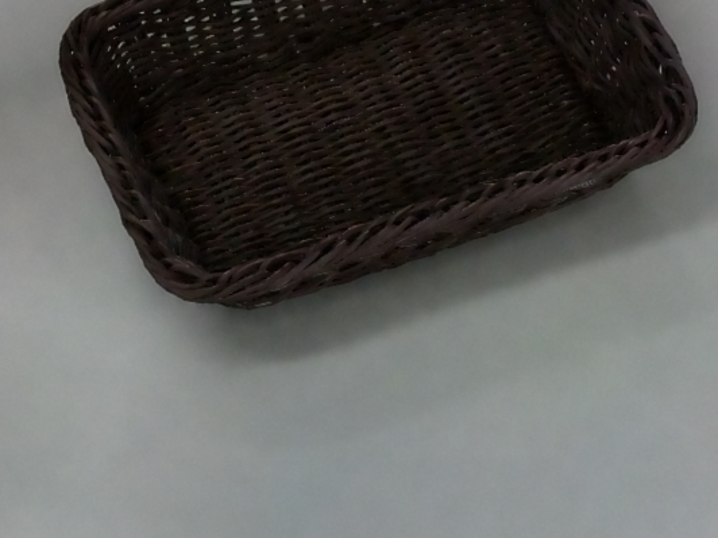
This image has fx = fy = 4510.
The distance between the lens and the dark brown wicker basket at 147,213 is 2.25 m.
The spot at pixel 605,472 is at a depth of 2.25 m.
Measured from the camera, the spot at pixel 570,325 is 2.30 m away.
The spot at pixel 482,19 is at a depth of 2.38 m.
